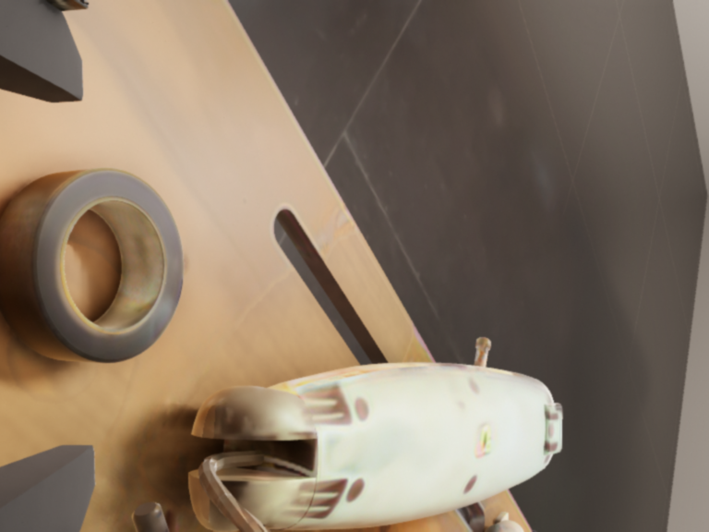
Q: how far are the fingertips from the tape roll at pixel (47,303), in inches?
1.0in

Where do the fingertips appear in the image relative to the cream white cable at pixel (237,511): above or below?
above

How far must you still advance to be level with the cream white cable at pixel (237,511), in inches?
1.0in

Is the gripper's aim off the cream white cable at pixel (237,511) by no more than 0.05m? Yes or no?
no

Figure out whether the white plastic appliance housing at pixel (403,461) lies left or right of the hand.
right

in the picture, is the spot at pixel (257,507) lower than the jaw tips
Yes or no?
yes

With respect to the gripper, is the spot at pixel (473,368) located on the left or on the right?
right

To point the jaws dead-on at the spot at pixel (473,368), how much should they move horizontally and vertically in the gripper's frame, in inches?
3.3in to the right and 2.1in down

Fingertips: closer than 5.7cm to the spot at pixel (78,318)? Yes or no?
yes

